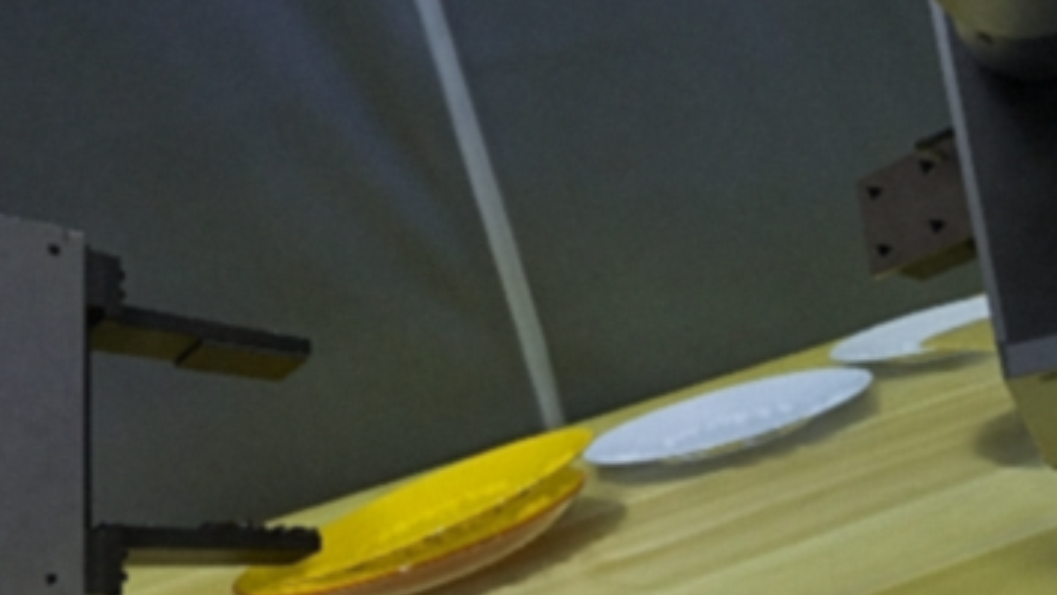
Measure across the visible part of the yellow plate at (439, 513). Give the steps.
Actual span: about 13.6 cm
Opposite edges: (267, 585), (592, 441)
Span in the image = sqrt((592 - 267)^2 + (585 - 441)^2) = 355 px
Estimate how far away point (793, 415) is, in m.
0.61
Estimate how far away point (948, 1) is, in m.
0.21
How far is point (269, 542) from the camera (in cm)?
49.5
